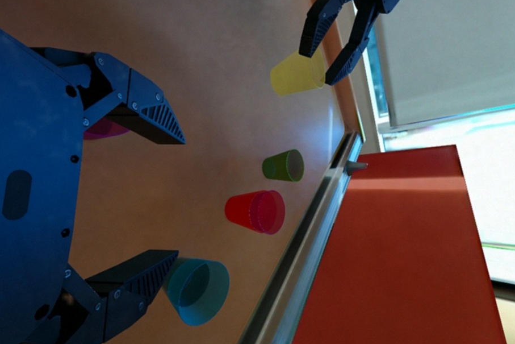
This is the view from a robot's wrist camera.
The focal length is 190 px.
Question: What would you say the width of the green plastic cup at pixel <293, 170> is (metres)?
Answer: 0.065 m

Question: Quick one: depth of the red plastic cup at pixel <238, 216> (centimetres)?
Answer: 34.6 cm

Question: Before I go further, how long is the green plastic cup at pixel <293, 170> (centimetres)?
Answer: 10.3 cm

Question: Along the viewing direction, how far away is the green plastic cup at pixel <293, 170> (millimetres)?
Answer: 486 mm

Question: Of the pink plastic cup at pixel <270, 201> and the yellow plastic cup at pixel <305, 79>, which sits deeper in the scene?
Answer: the pink plastic cup

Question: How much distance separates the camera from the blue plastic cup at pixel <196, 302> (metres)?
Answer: 0.286 m

